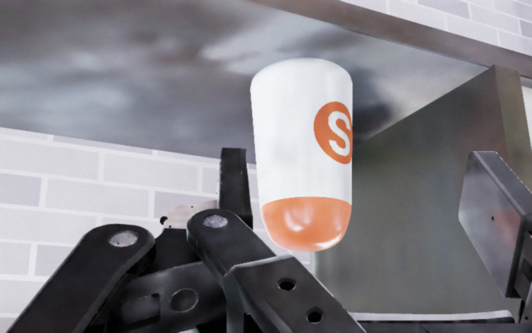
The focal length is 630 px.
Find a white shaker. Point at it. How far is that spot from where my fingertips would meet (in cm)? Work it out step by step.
Where the fingertips would meet: at (352, 172), depth ≈ 17.6 cm
White shaker: at (296, 128), depth ≈ 19.4 cm
Ahead = object depth − fingertip depth = 19.4 − 17.6 = 1.8 cm
Right of the fingertips ≈ -1.5 cm
Down from the fingertips ≈ -1.3 cm
Total distance = √(ahead² + right² + down²) = √(1.8² + (-1.5)² + (-1.3)²) = 2.7 cm
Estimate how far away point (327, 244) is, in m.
0.20
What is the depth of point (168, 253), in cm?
12.4
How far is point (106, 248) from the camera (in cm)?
11.5
